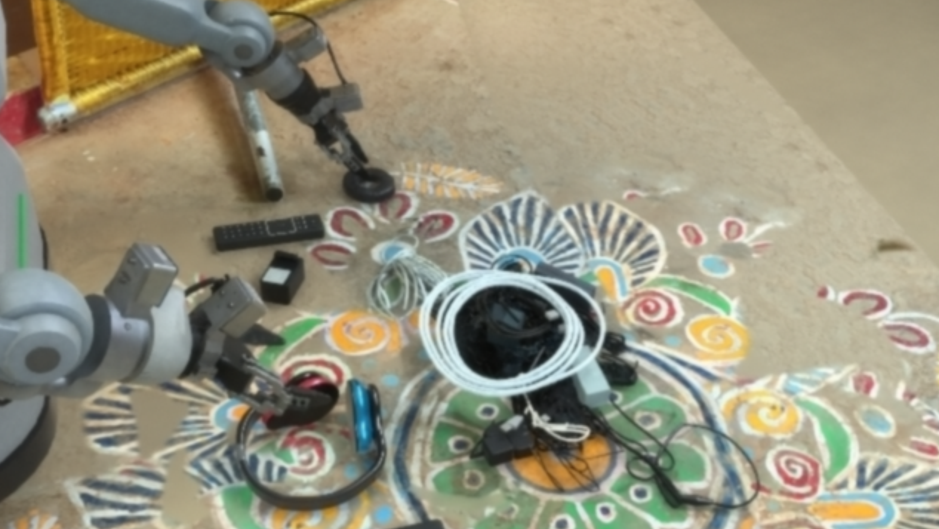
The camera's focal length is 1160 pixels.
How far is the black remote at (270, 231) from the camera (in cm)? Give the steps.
Physical size ≈ 16.1 cm
Endpoints: (213, 239), (324, 225)
Size in pixels = √((324 − 213)² + (239 − 225)²) = 112 px
Depth = focal length × physical size / size in pixels = 1160 × 16.1 / 112 = 166.8 cm
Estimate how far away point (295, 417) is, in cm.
145.3
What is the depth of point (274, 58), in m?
1.701
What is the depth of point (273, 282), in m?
1.628
